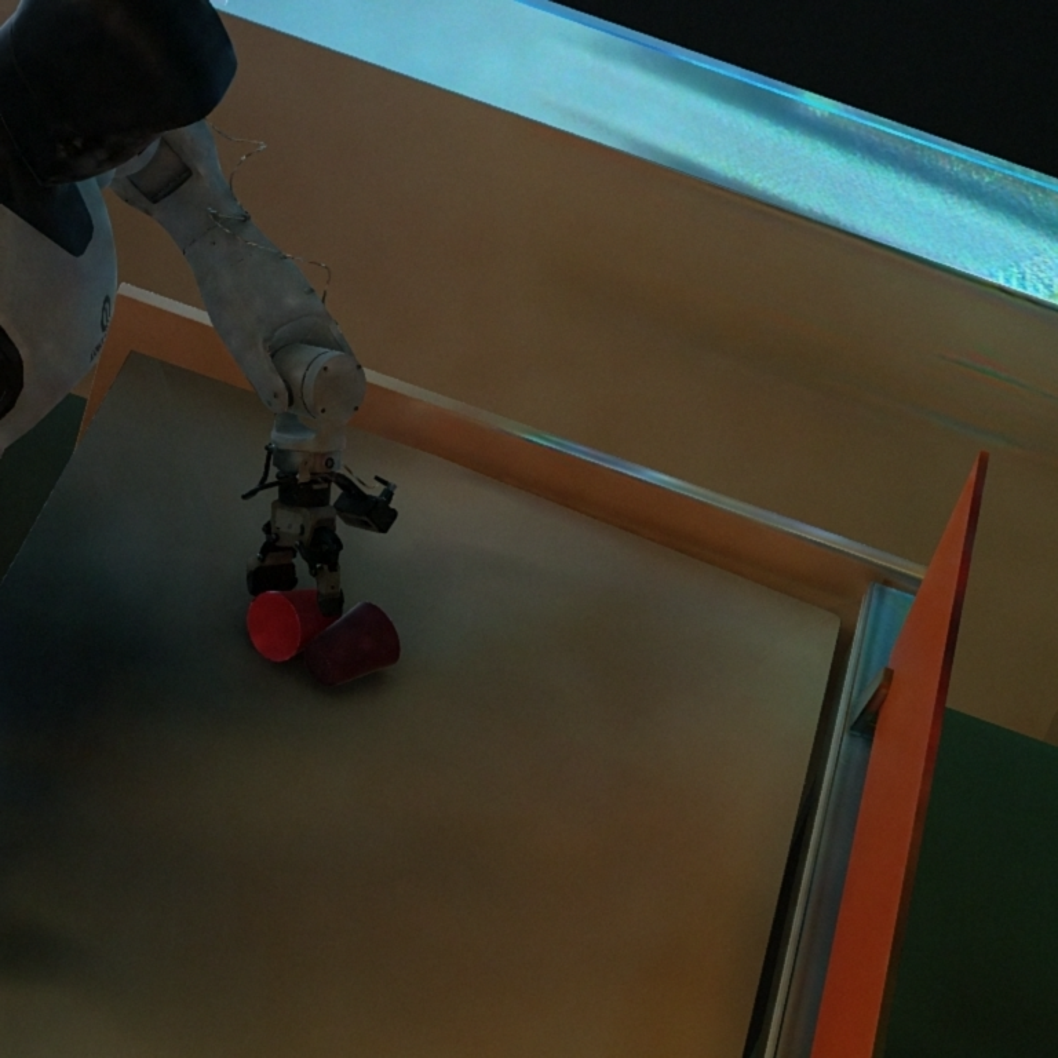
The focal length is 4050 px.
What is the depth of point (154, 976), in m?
3.987
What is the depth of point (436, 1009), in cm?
406.2
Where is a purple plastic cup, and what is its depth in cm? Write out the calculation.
Pixel: (350, 642)
Endpoints: (316, 680), (391, 621)
Apparent size = sqrt((391 - 316)**2 + (680 - 621)**2) = 95 px
Actual size ~ 10.4 cm
Distance from the camera = focal length * actual size / apparent size = 4050 * 10.4 / 95 = 443.4 cm
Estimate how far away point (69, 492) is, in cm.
454.9
